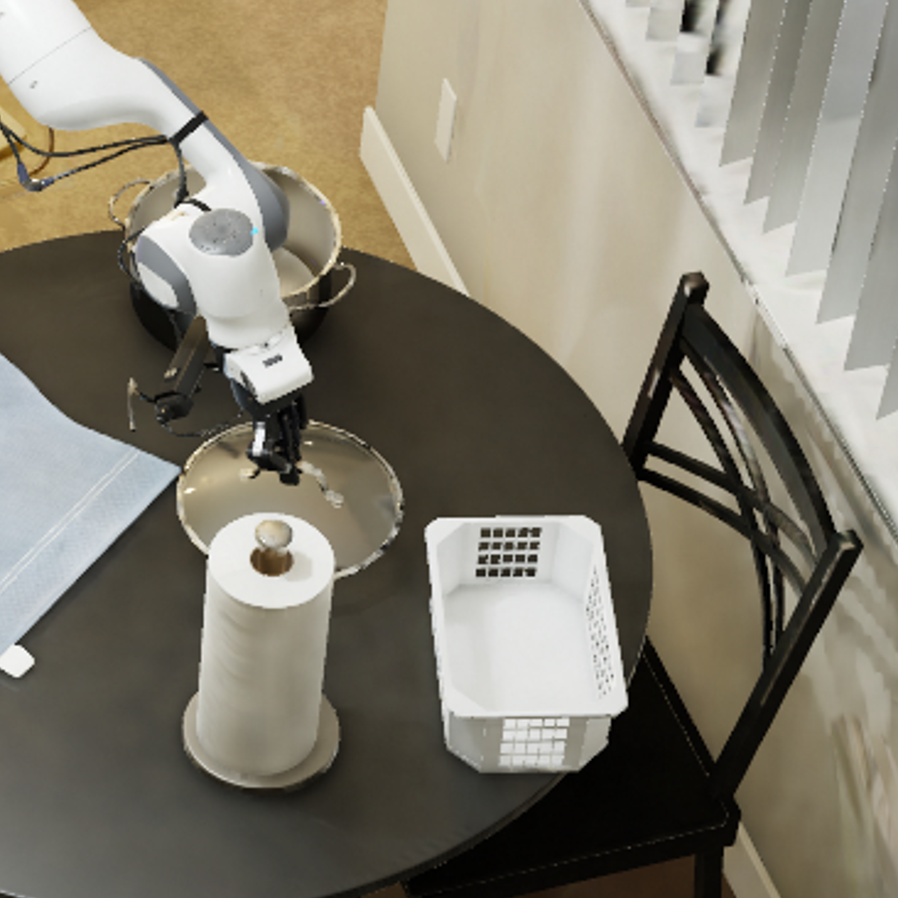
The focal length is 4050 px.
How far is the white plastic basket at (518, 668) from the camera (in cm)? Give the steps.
Actual size ≈ 29.1 cm
Opposite edges: (513, 517), (541, 770)
Size in the image = sqrt((541 - 513)^2 + (770 - 517)^2) = 255 px
Distance = focal length * actual size / size in the image = 4050 * 29.1 / 255 = 462.2 cm
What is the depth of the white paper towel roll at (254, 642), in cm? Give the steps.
Actual size ≈ 12.7 cm
Opposite edges: (203, 639), (326, 648)
Size in the image = sqrt((326 - 203)^2 + (648 - 639)^2) = 123 px
Distance = focal length * actual size / size in the image = 4050 * 12.7 / 123 = 418.2 cm
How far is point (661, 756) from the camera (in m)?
4.750
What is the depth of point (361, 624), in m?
4.462
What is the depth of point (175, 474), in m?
4.606
